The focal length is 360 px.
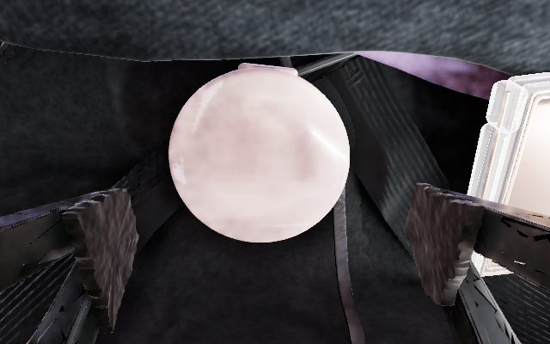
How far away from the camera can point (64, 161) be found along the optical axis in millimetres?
136

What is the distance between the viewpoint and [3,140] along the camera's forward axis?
4.94 inches

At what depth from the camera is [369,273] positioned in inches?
5.16

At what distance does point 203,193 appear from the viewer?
0.117 metres

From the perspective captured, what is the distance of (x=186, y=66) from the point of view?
12.8 cm

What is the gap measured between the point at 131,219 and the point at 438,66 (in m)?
0.101

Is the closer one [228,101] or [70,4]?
[70,4]

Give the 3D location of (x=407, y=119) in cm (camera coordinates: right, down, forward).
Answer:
(4.5, -1.8, 12.2)

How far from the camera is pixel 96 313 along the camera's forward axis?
0.080 meters

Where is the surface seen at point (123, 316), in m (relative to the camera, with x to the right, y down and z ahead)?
(-0.049, 0.047, 0.117)

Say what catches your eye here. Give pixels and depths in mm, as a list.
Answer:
- pink round cosmetic compact [274,150]: 112 mm

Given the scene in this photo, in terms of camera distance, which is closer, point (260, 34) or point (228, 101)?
point (260, 34)

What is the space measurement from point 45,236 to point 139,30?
0.048 meters

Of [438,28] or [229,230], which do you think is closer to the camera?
[438,28]

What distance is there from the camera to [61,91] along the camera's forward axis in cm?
12.0

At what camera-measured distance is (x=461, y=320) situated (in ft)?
0.253
